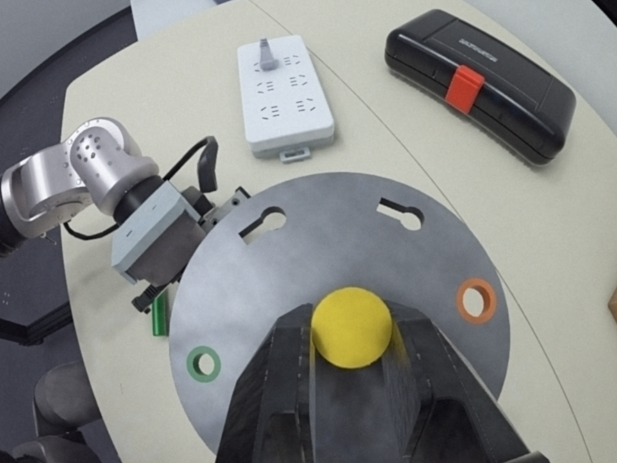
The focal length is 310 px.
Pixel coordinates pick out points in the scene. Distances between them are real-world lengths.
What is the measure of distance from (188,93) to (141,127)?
7.8 centimetres

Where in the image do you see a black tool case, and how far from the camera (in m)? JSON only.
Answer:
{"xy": [410, 48], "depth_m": 0.289}

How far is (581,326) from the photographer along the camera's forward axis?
8.33 inches

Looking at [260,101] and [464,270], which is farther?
[260,101]

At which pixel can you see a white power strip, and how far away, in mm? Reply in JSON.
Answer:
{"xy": [278, 98], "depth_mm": 295}

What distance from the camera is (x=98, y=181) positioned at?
16.4 cm

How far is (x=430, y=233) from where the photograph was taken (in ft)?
0.378

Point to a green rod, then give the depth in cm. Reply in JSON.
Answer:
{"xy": [159, 330], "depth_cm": 23.0}

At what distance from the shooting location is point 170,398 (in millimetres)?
217

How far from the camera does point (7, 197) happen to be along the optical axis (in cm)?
14.0

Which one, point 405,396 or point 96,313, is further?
point 96,313

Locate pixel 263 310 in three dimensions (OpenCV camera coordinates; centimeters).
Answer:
(-1.6, 2.9, 10.7)

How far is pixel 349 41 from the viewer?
379mm

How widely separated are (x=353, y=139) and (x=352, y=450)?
0.922 ft

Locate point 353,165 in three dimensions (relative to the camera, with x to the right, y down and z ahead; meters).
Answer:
(0.044, -0.065, 0.294)

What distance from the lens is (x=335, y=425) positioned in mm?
90

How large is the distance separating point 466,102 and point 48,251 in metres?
1.734

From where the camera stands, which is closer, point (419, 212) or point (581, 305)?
point (419, 212)

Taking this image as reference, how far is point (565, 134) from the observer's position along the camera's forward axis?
0.754 ft

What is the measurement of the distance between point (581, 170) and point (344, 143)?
0.319 meters
